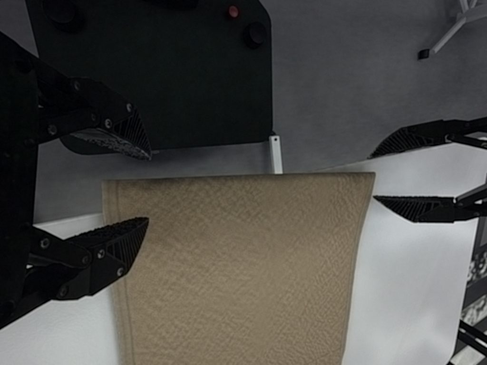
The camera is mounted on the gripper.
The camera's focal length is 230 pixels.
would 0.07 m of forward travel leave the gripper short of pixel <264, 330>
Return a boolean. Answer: True
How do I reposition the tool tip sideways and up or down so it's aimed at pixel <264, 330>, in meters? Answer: right by 0.109, down by 0.193
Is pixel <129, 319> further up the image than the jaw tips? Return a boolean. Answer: False
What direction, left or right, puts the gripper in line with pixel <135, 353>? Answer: left
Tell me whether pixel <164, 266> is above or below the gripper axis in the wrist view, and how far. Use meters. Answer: down by 0.081
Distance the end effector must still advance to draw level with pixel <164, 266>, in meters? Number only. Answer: 0.042
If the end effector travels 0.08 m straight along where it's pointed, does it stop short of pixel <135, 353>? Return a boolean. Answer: False
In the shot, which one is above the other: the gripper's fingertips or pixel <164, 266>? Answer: The gripper's fingertips
